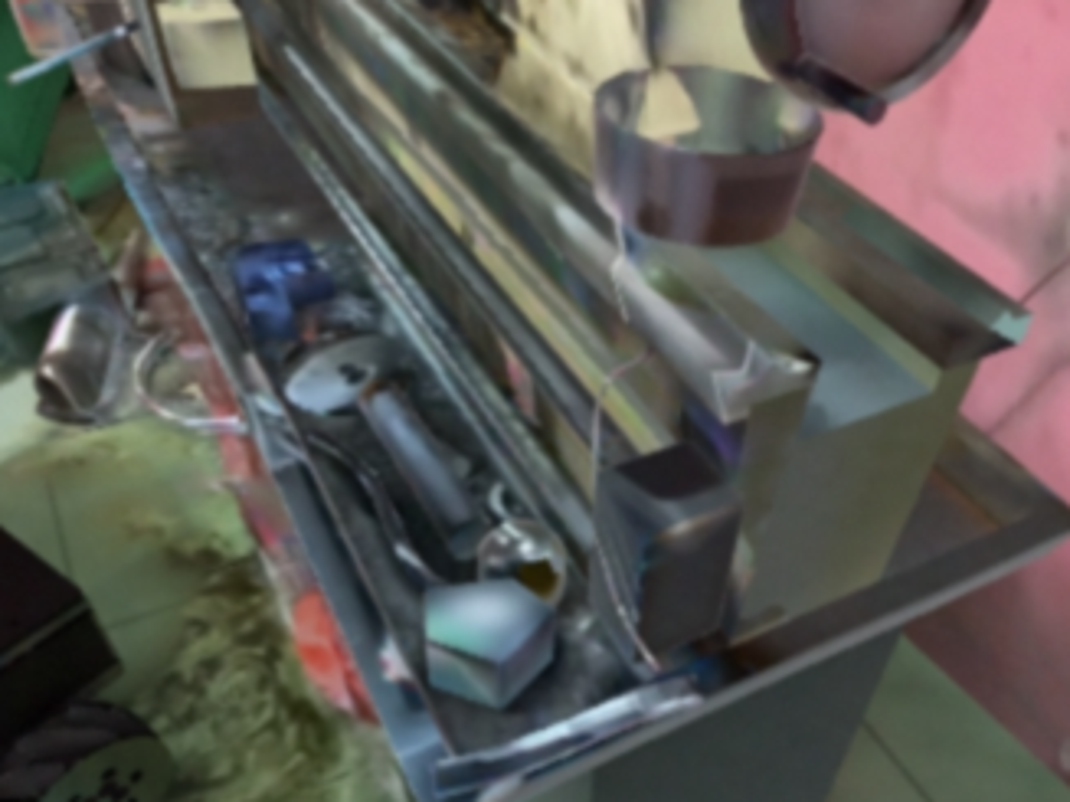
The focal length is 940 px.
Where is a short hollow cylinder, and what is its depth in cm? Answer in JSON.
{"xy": [728, 181], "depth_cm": 38.8}
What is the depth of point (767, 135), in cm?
45.3
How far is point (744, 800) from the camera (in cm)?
85.0
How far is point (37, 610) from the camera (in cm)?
88.2
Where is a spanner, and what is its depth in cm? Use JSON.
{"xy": [597, 725], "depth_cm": 48.0}
